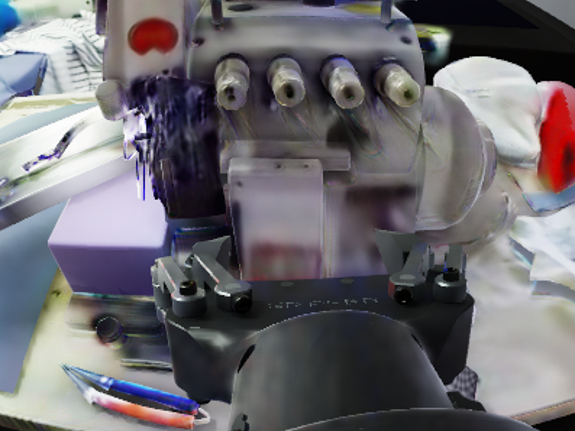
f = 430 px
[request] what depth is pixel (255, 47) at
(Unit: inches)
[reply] ~11.2in
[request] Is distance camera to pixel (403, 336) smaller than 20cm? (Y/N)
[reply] Y
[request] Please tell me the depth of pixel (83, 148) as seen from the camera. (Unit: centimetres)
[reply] ~38.9cm
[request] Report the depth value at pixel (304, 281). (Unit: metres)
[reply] ~0.146m
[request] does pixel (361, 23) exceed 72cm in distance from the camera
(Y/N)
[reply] N
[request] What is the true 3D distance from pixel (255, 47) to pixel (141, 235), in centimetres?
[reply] ~16.8cm
